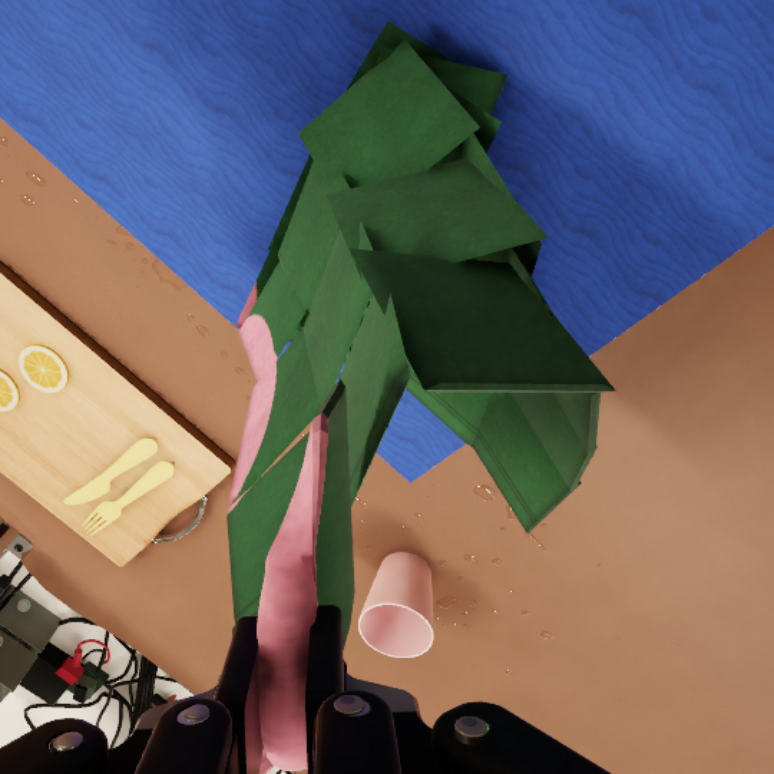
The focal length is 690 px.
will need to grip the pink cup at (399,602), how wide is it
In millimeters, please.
approx. 71mm
